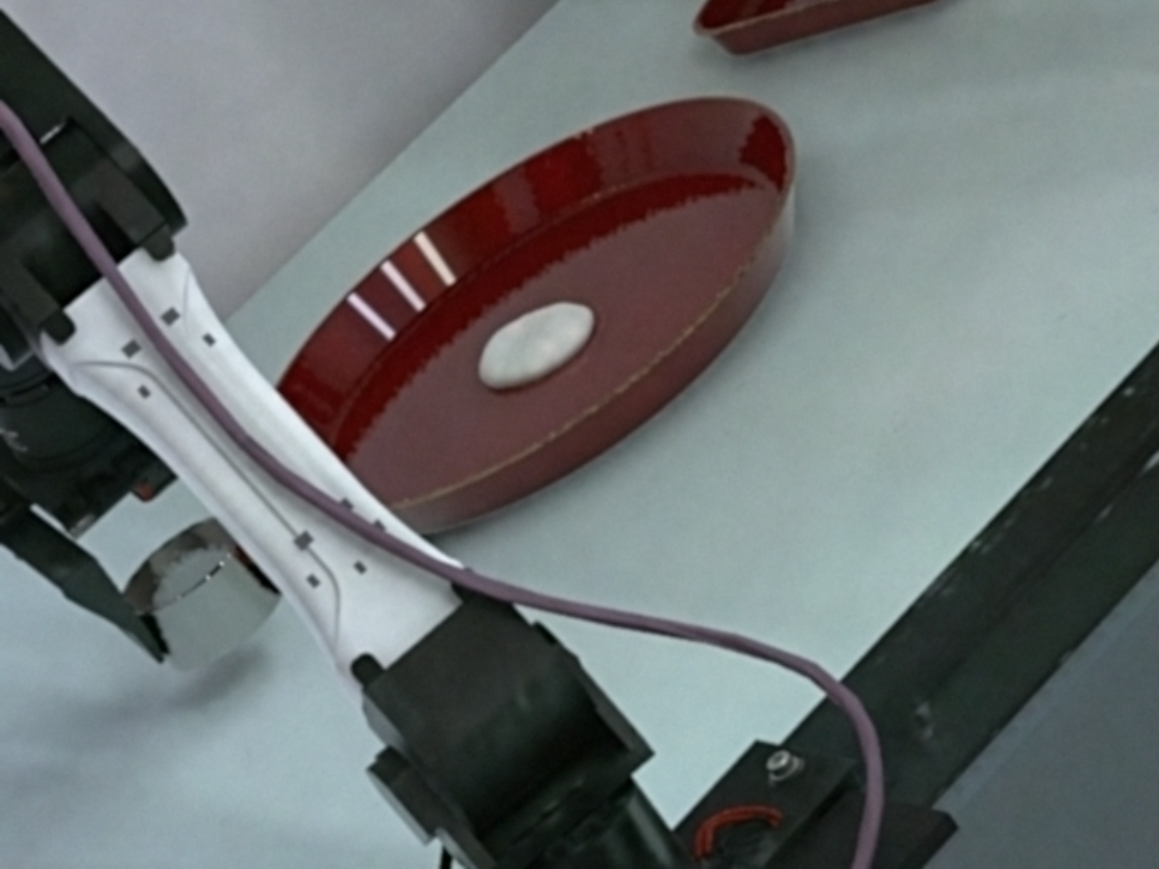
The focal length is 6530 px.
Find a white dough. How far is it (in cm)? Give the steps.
Pixel: (511, 365)
Endpoints: (479, 373), (592, 317)
Apparent size = sqrt((592 - 479)**2 + (373 - 317)**2) = 126 px
Physical size ~ 6.1 cm
Distance from the camera = focal length * physical size / apparent size = 6530 * 6.1 / 126 = 316.1 cm
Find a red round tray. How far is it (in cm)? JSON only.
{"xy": [380, 361], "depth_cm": 318.5}
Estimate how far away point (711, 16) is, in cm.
327.2
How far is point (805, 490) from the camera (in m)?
2.840
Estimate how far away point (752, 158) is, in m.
3.128
